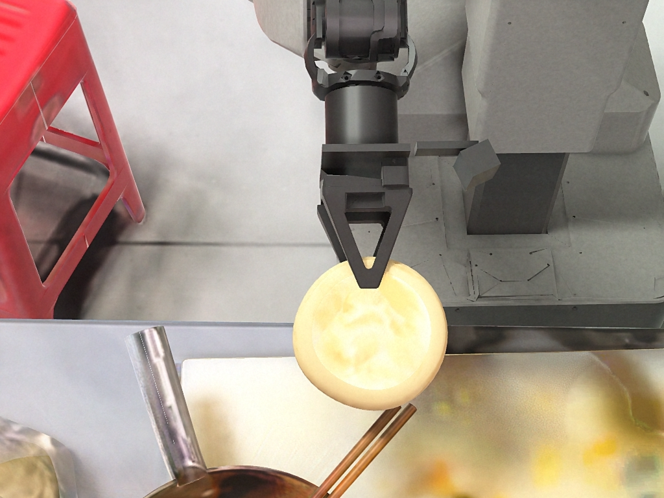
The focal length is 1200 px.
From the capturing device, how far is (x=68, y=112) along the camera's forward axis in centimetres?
222.3

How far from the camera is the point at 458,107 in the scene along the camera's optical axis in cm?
179.7

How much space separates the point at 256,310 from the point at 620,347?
0.993 metres

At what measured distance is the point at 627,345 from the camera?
3.588ft

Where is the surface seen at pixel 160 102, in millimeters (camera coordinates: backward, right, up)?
(-2246, -321, 275)

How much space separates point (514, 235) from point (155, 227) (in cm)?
64.8

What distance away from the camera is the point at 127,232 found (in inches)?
82.01

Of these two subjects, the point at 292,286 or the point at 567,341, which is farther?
the point at 292,286

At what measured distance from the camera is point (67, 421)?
103.6 cm

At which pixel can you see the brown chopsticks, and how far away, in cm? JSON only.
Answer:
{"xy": [388, 437], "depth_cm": 92.2}

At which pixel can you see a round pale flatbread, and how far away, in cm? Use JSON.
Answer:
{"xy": [344, 331], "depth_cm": 89.2}

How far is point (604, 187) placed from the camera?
1.859 meters

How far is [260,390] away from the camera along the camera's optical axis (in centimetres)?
104.2

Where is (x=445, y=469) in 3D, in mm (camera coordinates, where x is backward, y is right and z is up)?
(-1008, 95, -185)

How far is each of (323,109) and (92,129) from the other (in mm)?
428

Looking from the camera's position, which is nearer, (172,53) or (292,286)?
(292,286)

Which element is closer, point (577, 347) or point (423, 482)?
point (423, 482)

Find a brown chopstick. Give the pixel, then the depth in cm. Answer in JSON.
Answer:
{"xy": [367, 440], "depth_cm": 92.3}

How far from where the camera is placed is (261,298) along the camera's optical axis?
79.48 inches

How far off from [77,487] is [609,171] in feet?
3.717
